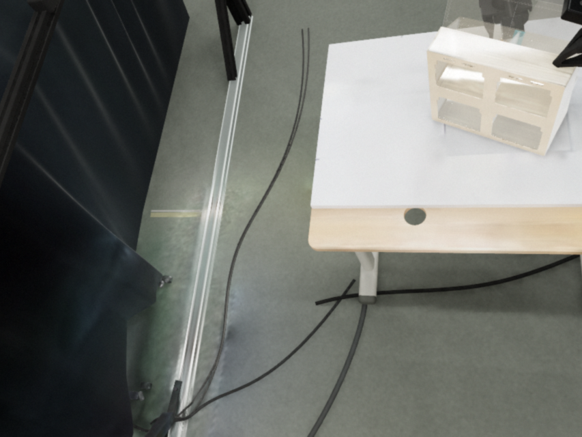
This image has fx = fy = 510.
Question: What's the spatial distance between point <256, 242> and point <99, 166> in metres? Reply in plain English.
Answer: A straight line from point <256, 242> to point <99, 166> would be 0.66 metres long.

Question: What's the spatial distance between point <220, 249> and point <537, 219> in metres? Reply in plain English.
Answer: A straight line from point <220, 249> to point <537, 219> would be 1.27 metres long.

Question: What's the spatial distance between point <537, 315> and point <366, 205> in metres? Reply in plain English.
Answer: A straight line from point <537, 315> to point <366, 205> would be 0.82 metres long.

Question: How much farther into the scene does point <537, 315> lie than point <366, 205> in metres? Reply in plain English.
Answer: Along the optical axis, point <537, 315> is offset behind point <366, 205> by 0.43 metres.

